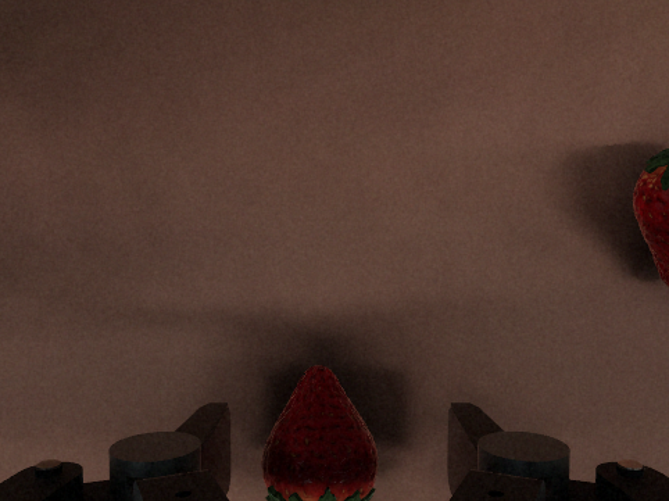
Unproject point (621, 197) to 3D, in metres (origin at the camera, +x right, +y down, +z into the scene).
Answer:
(0.084, -0.015, 0.192)

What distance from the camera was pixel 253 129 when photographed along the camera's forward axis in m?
0.191

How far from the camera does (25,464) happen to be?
195 millimetres

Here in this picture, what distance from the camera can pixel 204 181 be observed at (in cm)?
19.2

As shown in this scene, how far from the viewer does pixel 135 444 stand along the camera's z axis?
131 mm

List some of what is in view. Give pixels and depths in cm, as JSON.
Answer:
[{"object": "strawberry", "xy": [321, 473], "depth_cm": 16.1}]

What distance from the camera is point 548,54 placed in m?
0.190

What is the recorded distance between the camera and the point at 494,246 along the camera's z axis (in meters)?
0.193

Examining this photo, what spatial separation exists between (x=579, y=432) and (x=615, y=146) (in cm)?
8.5

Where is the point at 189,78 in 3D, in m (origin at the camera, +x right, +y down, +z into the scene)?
(-0.042, -0.050, 0.190)

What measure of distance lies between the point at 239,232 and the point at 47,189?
5.7 centimetres

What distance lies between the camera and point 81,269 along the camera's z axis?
0.193m

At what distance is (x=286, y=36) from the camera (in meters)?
0.190

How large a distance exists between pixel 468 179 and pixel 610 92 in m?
0.048

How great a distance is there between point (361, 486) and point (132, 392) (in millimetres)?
75
